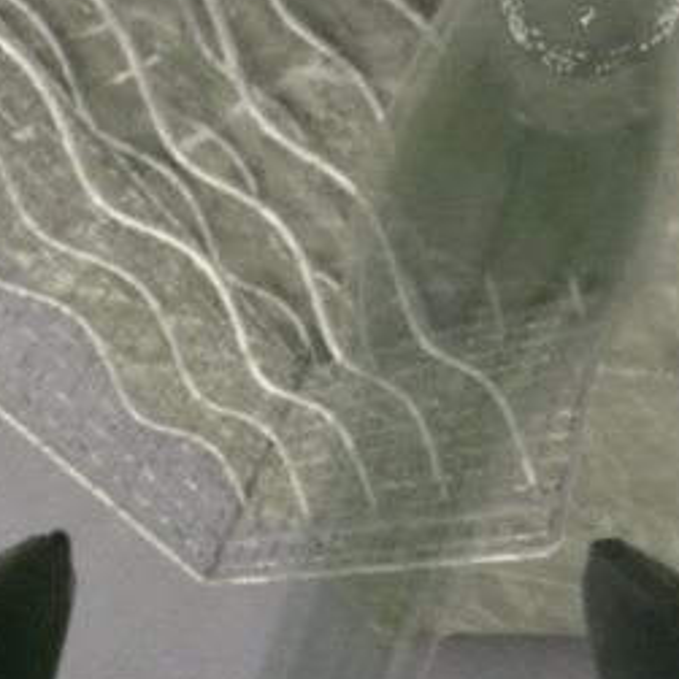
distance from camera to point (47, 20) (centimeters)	43.4
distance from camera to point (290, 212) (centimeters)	46.4
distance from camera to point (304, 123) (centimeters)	42.3
